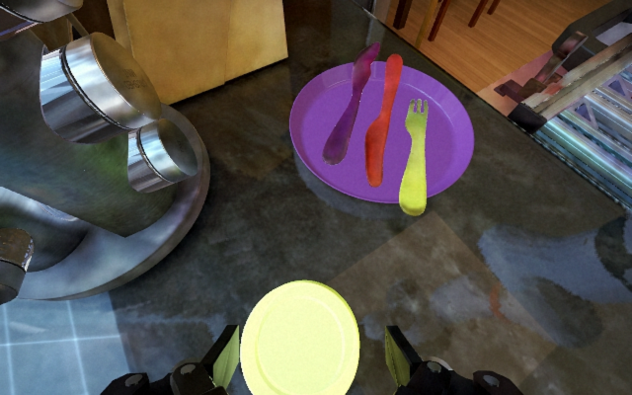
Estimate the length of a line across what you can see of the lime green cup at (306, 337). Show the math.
True size ≈ 5.5 cm
Opposite edges: (242, 337), (359, 337)
Apparent size = 359 - 242 = 117 px
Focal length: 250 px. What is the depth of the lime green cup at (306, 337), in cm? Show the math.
Distance from the camera = focal length · true size / apparent size = 250 · 5.5 / 117 = 11.8 cm
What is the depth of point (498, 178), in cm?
25.3
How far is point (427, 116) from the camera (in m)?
0.277
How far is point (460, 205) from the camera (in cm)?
24.0
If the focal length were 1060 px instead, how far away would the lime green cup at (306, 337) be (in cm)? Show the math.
Distance from the camera = focal length · true size / apparent size = 1060 · 5.5 / 117 = 49.8 cm
